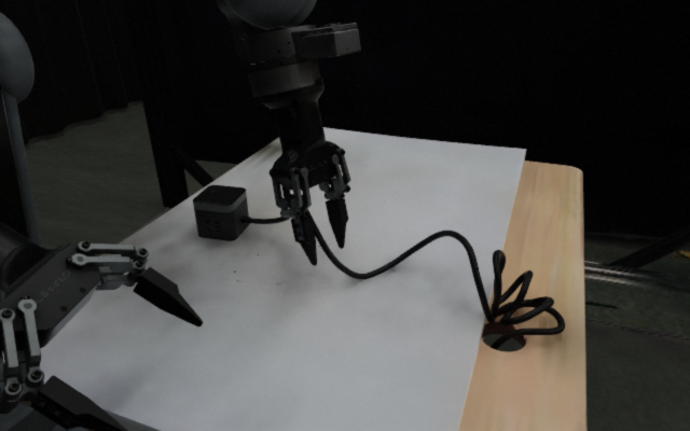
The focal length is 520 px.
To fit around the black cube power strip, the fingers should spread 76 mm.
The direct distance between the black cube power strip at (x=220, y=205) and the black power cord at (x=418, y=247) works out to 271 mm.
